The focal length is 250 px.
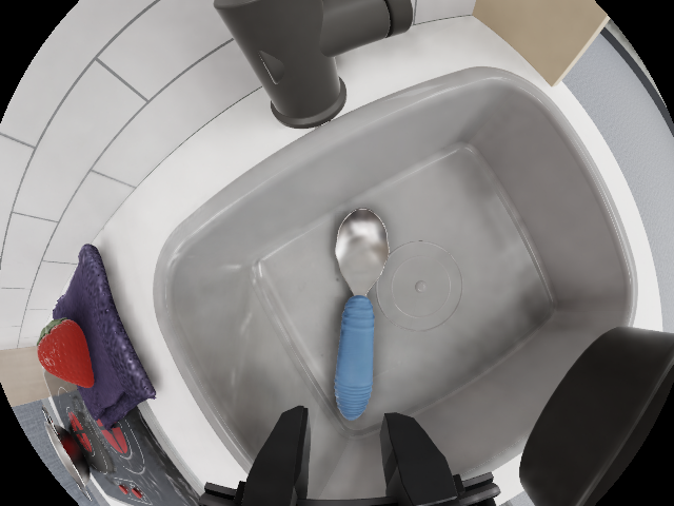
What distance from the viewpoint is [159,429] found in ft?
0.32

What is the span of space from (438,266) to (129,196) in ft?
0.67

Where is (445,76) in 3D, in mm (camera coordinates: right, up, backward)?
(52, 84, -90)

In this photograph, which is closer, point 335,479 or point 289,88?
point 289,88

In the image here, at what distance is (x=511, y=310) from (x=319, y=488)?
166mm

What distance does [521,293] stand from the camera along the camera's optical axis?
0.14m

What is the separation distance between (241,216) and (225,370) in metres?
0.08

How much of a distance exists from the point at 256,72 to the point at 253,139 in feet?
0.13

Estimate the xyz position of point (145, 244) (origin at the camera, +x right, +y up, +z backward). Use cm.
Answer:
(-10.6, 0.5, -11.0)

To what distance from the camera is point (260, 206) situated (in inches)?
4.28

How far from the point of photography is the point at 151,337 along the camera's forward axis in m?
0.10

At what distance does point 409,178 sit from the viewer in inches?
6.20

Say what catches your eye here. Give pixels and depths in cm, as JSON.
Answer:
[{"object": "purple towel", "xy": [92, 291], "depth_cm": 9.3}, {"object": "tap lever", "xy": [401, 13], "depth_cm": 5.7}, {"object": "red toy food", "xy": [65, 328], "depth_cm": 7.7}, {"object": "blue handled metal spoon", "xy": [360, 226], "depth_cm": 15.4}]

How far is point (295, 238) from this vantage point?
163 mm

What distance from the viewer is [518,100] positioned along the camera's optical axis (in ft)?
0.30

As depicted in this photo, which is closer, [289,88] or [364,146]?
[289,88]

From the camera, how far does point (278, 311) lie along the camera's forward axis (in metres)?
0.16
